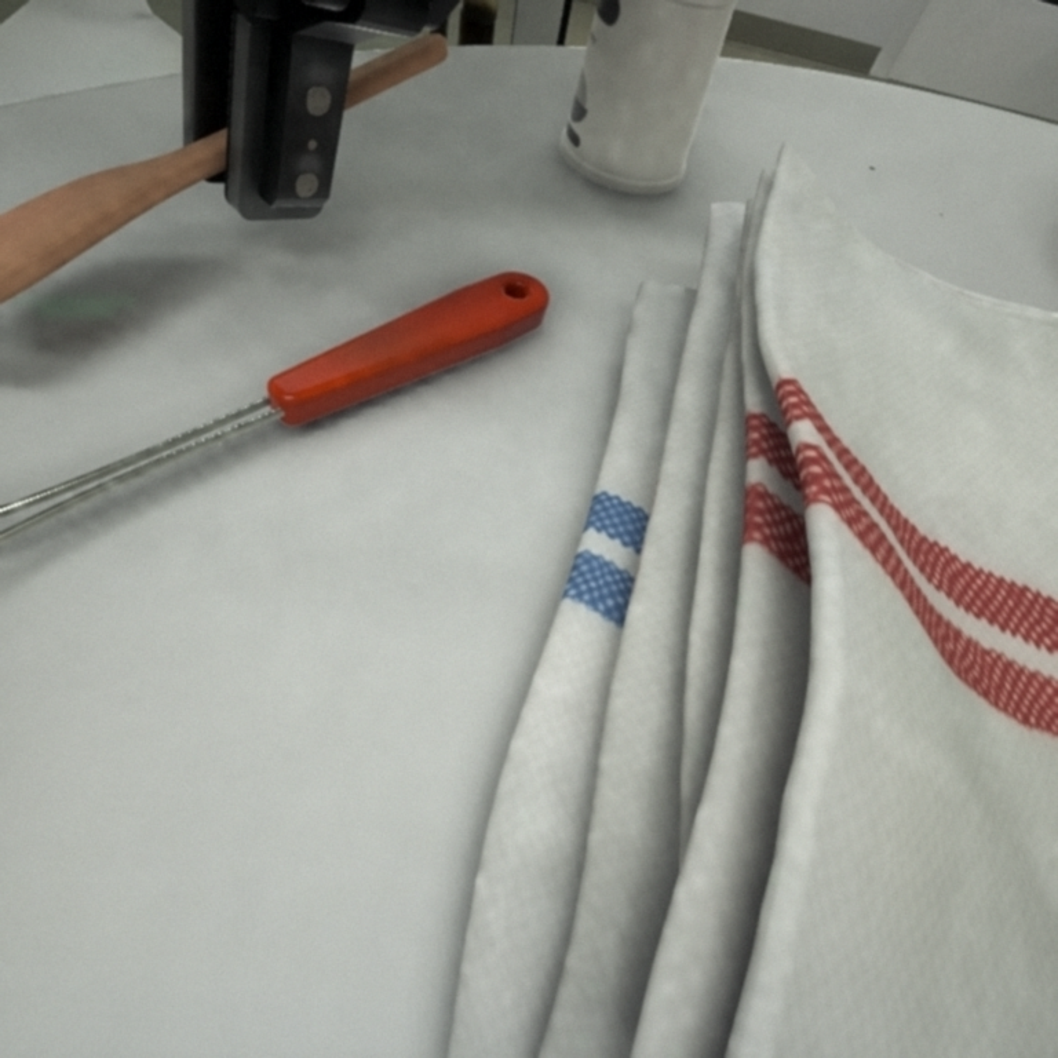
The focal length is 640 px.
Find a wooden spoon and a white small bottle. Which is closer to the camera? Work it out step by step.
Wooden spoon: pixel (79, 227), depth ≈ 11.5 cm
White small bottle: pixel (639, 90), depth ≈ 18.5 cm
Compare the depths: 11.5 < 18.5
Answer: wooden spoon
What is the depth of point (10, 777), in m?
0.089
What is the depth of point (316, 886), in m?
0.088
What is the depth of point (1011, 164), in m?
0.282
